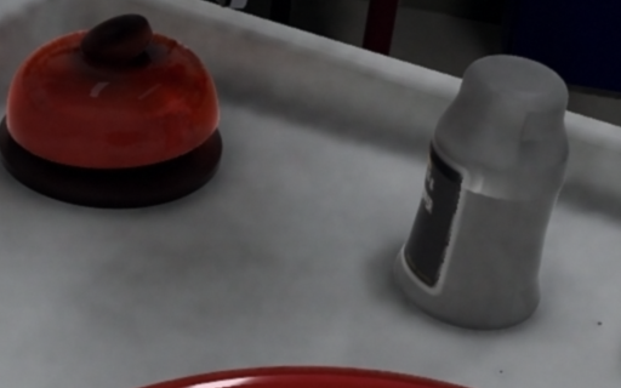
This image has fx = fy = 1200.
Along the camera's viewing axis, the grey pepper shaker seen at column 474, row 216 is 32.0 cm out.
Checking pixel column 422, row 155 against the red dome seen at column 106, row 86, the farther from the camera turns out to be pixel column 422, row 155.
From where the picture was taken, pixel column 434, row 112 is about 40.8 cm away.
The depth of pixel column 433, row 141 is 32.7 cm.
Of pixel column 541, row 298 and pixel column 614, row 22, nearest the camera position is pixel column 541, row 298.
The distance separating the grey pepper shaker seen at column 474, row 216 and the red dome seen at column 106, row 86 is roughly 11.7 cm.
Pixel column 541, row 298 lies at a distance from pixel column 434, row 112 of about 8.5 cm.
